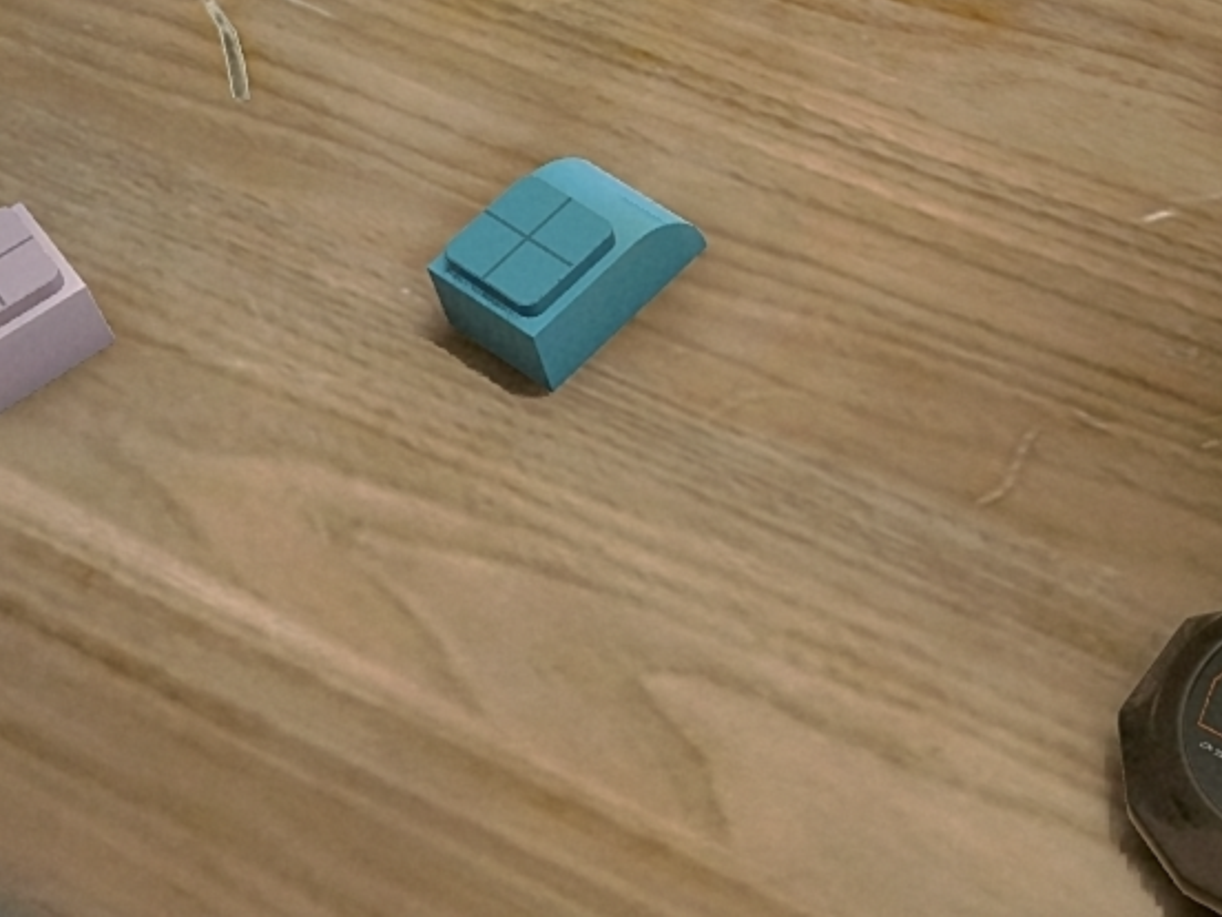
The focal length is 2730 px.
Quick check: the blue toy building block located at (521, 304) wider than 10cm?
A) Yes B) No
Answer:
B
Tell me the distance from the viewpoint to the purple toy building block located at (12, 302).
A) 56cm B) 101cm
Answer:
A
How far back from the lens is the blue toy building block located at (521, 304)?
A) 184cm B) 55cm C) 100cm D) 30cm
Answer:
B
